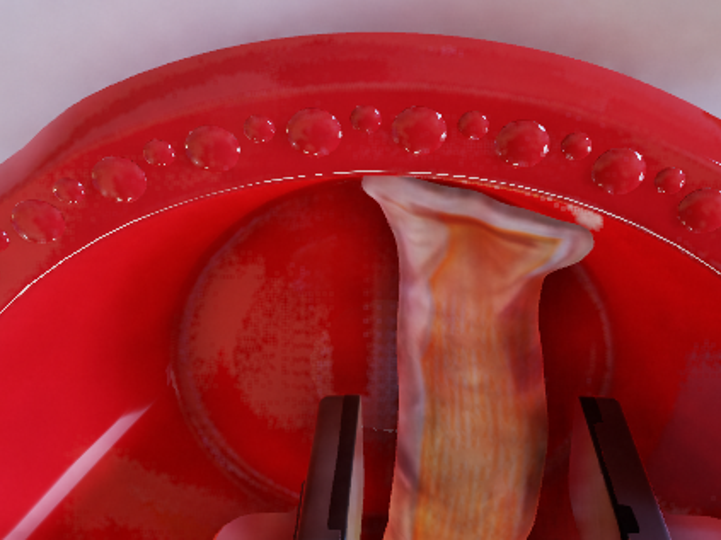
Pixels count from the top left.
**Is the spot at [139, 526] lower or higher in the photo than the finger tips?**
In the photo, the spot at [139, 526] appears lower than the finger tips.

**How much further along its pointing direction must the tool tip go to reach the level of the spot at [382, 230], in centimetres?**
I'd say 0.5 centimetres.

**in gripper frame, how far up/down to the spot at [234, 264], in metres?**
You'd move 0.030 metres up.

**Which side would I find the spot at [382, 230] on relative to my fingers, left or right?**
Left, no doubt.

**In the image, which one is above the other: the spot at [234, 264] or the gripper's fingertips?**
The spot at [234, 264] appears above the gripper's fingertips in the image.

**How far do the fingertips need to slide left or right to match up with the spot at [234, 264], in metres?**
It comes to 0.040 metres to the left.

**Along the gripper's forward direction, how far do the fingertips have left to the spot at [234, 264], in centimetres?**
Something like 0.6 centimetres.

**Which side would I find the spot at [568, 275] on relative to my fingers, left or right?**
Pretty sure it's right.

